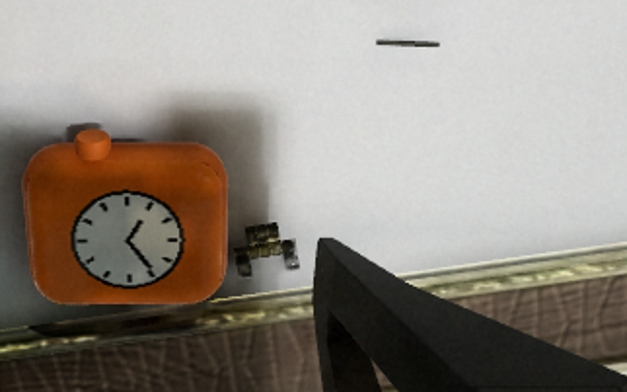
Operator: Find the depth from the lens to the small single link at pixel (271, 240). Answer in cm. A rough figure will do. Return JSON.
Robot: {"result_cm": 21}
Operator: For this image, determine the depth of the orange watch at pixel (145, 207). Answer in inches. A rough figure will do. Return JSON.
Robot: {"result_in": 7}
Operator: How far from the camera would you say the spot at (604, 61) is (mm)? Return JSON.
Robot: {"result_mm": 200}
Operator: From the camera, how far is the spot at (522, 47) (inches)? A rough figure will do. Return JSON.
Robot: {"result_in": 8}
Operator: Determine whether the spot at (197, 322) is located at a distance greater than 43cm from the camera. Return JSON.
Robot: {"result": false}
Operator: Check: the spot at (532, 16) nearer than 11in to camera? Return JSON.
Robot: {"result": true}
